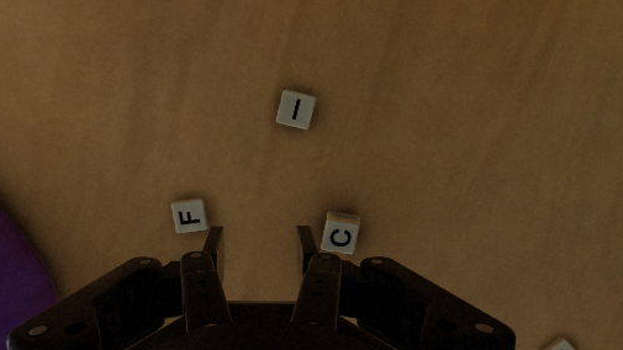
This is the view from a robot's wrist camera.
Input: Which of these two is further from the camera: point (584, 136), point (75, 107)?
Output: point (584, 136)
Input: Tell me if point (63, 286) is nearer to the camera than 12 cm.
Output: Nope.
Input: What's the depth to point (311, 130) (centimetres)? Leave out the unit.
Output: 24.1
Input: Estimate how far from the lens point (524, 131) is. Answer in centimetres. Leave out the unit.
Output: 25.7
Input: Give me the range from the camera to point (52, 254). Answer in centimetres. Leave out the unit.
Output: 23.6
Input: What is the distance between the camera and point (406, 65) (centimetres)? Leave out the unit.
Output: 24.1
